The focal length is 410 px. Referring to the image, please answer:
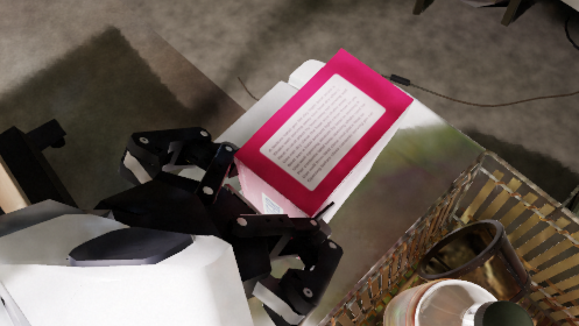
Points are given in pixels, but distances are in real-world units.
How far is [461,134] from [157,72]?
4.505 ft

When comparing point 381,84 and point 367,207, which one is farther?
point 367,207

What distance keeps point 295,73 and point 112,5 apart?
4.809ft

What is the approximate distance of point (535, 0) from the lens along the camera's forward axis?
5.612ft

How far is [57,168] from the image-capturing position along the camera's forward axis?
1464mm

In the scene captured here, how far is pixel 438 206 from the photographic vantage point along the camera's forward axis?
376 millimetres

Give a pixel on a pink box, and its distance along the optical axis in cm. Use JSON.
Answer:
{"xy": [274, 163], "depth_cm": 26.5}

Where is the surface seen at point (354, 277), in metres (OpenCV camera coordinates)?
(0.069, 0.121, 0.429)

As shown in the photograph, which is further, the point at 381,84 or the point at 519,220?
the point at 519,220

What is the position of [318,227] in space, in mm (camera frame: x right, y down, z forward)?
(18, 40, 252)

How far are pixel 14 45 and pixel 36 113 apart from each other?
357 mm

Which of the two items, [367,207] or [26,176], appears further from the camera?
[26,176]

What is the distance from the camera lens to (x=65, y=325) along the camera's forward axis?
99mm

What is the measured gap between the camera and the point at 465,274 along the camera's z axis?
34.8 centimetres

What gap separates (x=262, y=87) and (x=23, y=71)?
96.8 centimetres

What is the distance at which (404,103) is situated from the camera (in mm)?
293

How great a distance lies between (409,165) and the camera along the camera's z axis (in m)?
0.472

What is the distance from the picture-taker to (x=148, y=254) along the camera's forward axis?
3.92 inches
